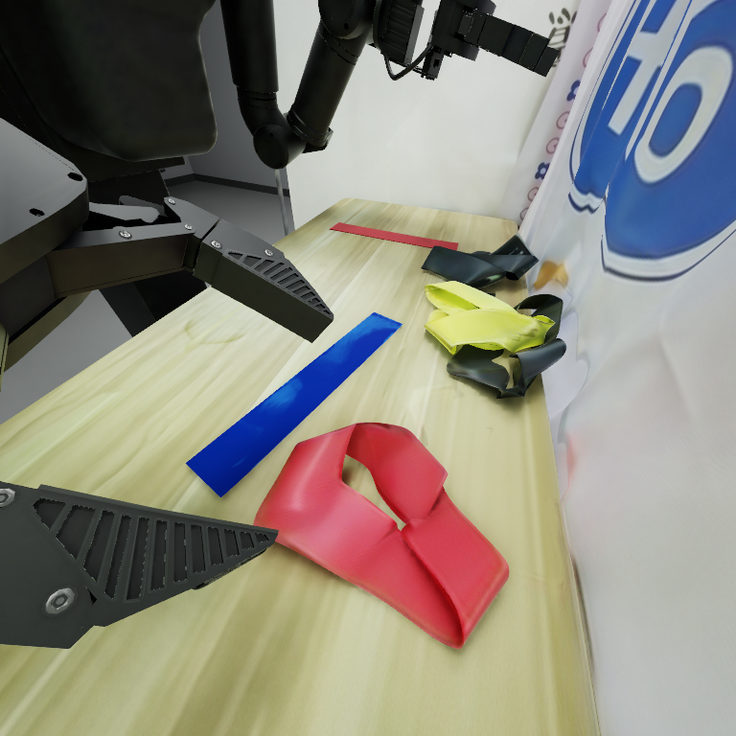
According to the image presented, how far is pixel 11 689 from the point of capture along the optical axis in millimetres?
151

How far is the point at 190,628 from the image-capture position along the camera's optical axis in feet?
0.557

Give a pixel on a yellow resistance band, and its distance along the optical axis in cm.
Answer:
(516, 333), 33.6 cm

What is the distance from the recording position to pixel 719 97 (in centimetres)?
18.3

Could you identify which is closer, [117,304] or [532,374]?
[532,374]

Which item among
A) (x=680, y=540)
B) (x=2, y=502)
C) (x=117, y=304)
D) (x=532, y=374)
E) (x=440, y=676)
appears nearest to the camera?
(x=2, y=502)

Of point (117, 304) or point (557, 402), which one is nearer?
point (557, 402)

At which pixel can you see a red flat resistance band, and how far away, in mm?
(360,232), 642 mm

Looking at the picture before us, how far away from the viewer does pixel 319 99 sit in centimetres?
51.1

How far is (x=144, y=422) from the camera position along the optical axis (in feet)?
0.886

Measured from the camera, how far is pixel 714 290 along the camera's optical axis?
0.156 m

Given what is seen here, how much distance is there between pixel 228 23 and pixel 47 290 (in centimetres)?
65.9

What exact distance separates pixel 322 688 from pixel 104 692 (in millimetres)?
117

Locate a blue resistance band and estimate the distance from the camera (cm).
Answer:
[308, 387], 30.5 cm

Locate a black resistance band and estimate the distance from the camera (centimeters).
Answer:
(491,373), 33.0 centimeters

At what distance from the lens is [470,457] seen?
10.09 inches

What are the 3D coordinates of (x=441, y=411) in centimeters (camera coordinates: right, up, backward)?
(7.7, -4.6, -29.2)

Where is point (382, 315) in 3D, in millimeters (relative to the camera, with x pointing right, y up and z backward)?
(22, 76, -407)

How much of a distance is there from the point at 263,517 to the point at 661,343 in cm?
28.3

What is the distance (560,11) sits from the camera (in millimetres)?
514

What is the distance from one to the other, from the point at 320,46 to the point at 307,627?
0.751m
